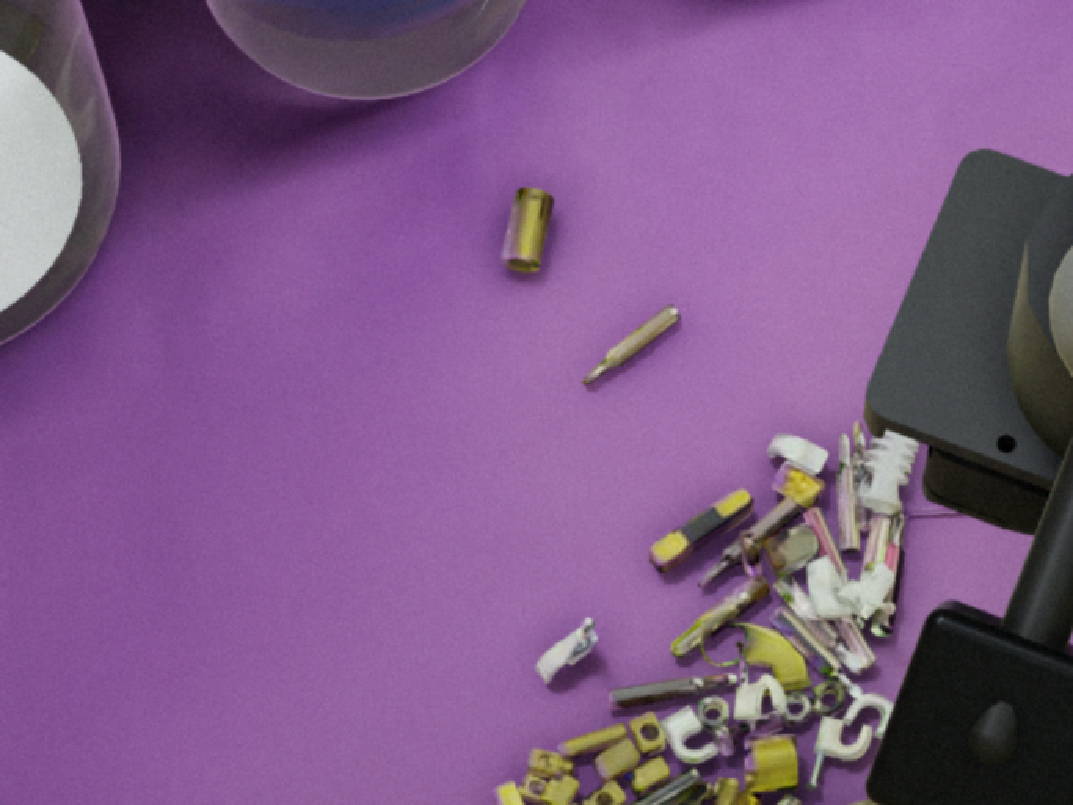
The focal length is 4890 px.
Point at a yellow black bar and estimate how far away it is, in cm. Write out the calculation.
Location: (686, 540)
Edge pixels: (651, 563), (751, 496)
Size in pixels = √((751 - 651)² + (563 - 496)²) = 120 px
Actual size ≈ 2.9 cm
Distance from the camera = focal length · actual size / size in pixels = 4890 · 2.9 / 120 = 118.2 cm
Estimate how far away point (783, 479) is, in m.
1.17
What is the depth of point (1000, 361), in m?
1.01
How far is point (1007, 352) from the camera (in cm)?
100.7
